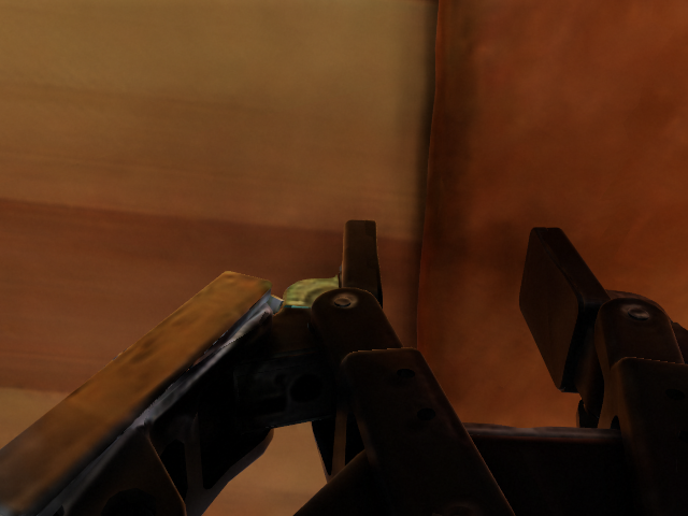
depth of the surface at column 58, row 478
~0.076 meters.

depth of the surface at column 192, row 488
~0.106 meters.

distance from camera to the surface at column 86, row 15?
~0.159 meters.

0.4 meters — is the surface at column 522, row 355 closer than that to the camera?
Yes.

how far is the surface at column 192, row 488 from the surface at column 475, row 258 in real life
~0.102 meters.

